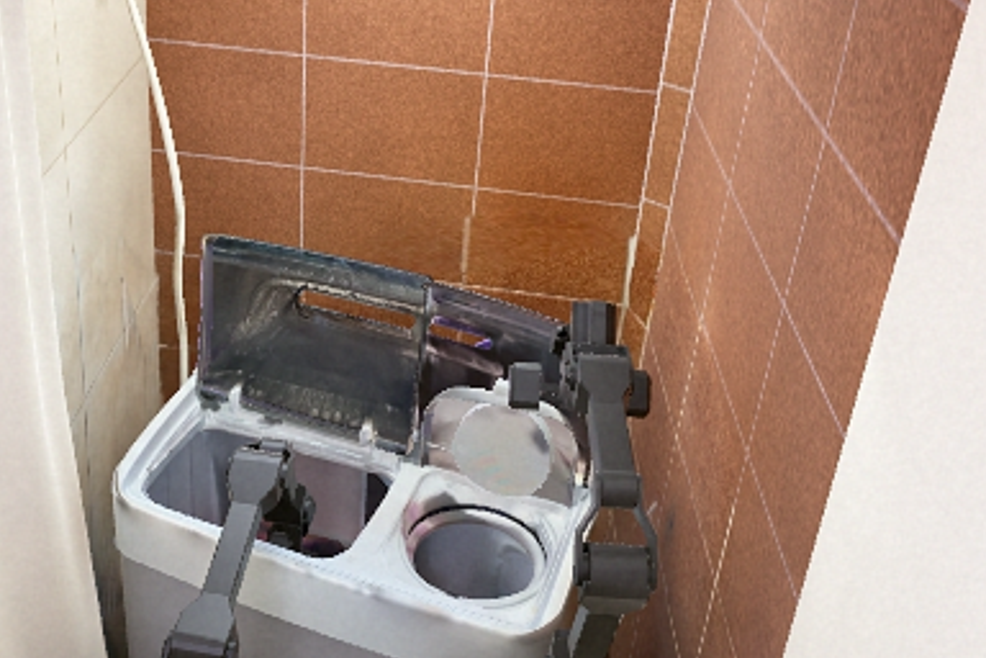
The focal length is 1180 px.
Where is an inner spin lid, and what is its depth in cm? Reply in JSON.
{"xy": [473, 415], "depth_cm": 179.9}
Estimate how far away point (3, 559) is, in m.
1.36
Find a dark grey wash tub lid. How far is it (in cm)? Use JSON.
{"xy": [327, 384], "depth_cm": 194.3}
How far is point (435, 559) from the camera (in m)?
1.91
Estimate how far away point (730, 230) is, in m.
1.66
